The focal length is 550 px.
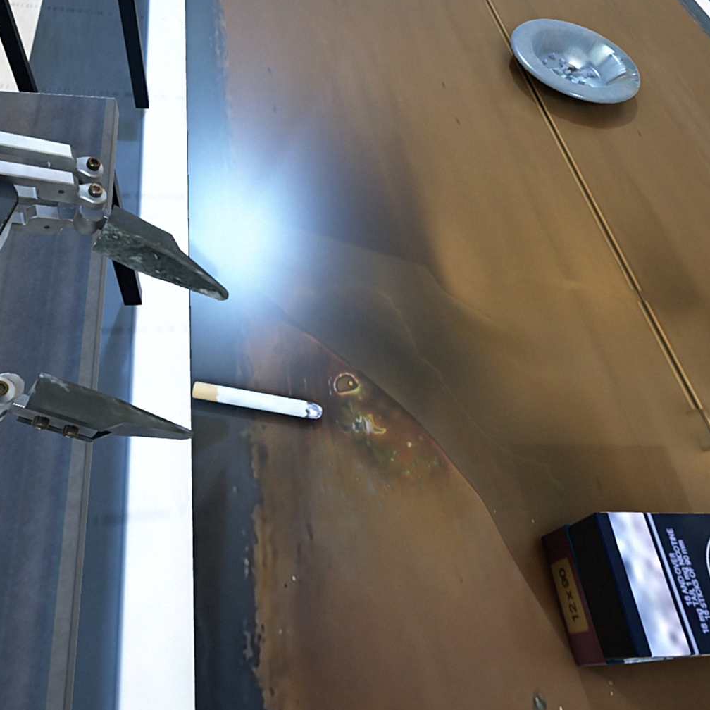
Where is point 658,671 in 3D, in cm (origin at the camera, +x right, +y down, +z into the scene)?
(14.1, 14.7, 25.6)

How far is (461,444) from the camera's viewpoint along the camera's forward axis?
29.8 centimetres

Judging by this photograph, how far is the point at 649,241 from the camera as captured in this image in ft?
1.370

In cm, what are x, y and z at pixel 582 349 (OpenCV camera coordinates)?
(14.4, -0.3, 34.9)

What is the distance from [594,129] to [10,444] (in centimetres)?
63.2

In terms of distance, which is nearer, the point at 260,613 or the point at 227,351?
the point at 260,613

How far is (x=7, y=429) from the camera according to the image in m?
0.563

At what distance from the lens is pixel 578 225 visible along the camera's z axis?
1.352ft

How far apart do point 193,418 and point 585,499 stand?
210 millimetres

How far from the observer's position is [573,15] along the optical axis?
1.945 feet

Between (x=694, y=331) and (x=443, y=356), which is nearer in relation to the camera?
(x=443, y=356)

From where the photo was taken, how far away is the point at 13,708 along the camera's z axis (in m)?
0.450

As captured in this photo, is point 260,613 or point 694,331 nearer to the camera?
point 260,613

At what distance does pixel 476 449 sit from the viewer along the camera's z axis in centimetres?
29.8

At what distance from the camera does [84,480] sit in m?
0.556

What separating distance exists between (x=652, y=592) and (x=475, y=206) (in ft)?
0.894

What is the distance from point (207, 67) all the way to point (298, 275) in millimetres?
210
